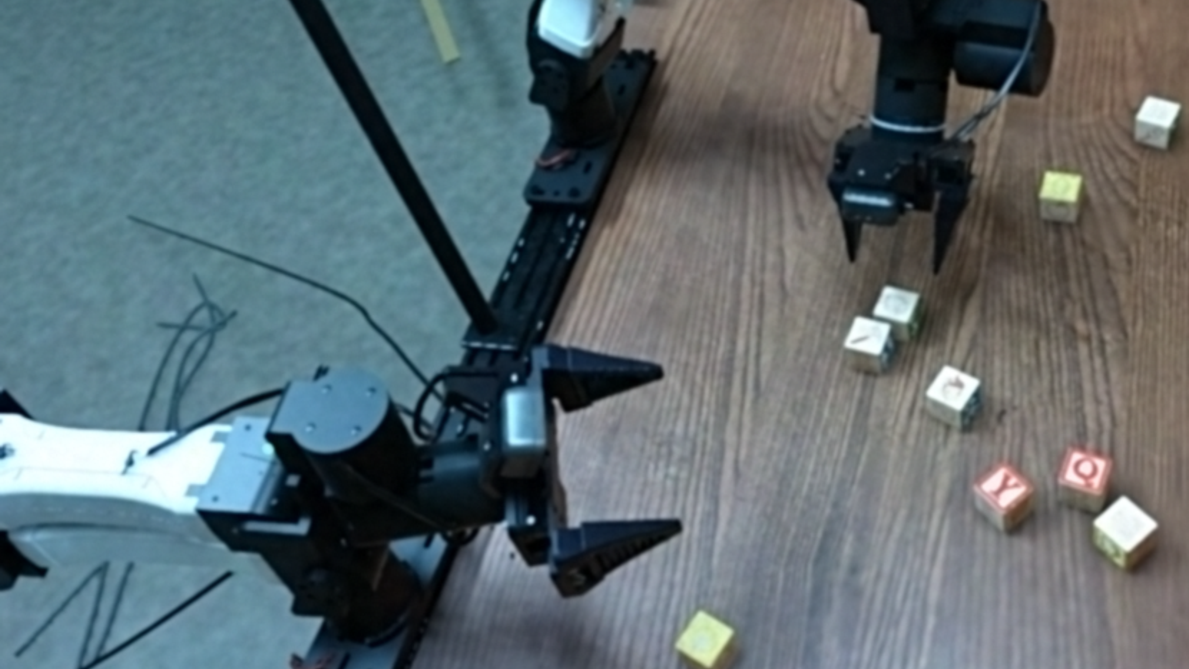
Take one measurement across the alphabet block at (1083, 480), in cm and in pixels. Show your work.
Real span ≈ 4.1 cm
Opposite edges: (1075, 507), (1093, 454)
Span in the image = √((1093 − 1075)² + (507 − 454)²) = 56 px
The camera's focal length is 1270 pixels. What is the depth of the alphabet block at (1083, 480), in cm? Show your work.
Distance = focal length × real span / span in the image = 1270 × 4.1 / 56 = 93.0 cm
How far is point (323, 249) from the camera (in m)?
2.324
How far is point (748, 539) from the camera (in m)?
0.953
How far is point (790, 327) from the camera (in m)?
1.084
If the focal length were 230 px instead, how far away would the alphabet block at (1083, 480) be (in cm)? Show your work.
Distance = focal length × real span / span in the image = 230 × 4.1 / 56 = 16.8 cm
